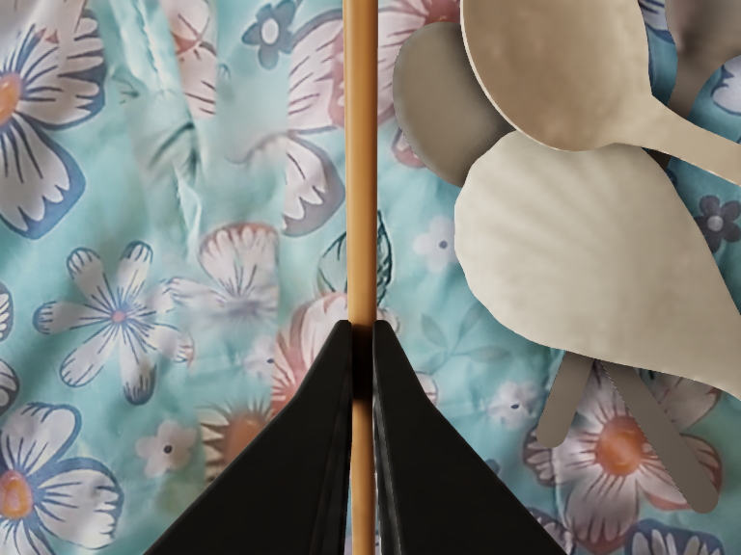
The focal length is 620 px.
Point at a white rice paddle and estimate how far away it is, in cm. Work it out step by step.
Position in the image: (615, 298)
Opposite edges: (454, 207), (725, 283)
Size in the image = sqrt((725 - 454)^2 + (283 - 207)^2) = 281 px
Physical size: about 8.9 cm
Distance from the camera = focal length * physical size / size in the image = 620 * 8.9 / 281 = 19.6 cm
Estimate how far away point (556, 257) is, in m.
0.187
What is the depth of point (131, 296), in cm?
21.5
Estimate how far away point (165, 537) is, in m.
0.069
